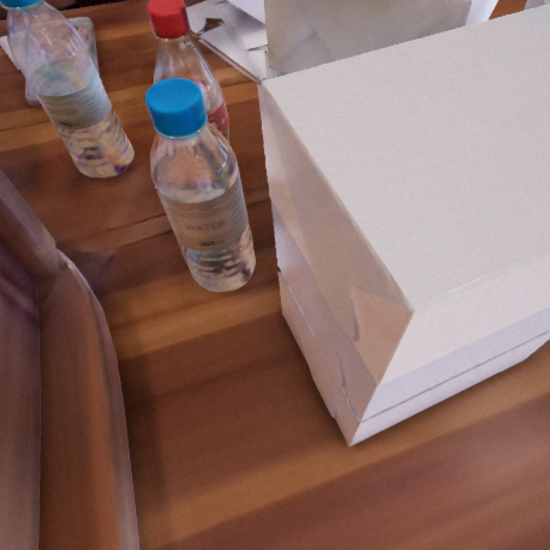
(1) Before the grasp: does the clear water bottle at pixel (205,186) fit within a 8.9 centimeters grip aperture? (yes/no)
Solution: yes
(2) Checking: how far is the clear water bottle at pixel (205,186) from my camera right now?
Solution: 26.3 centimeters
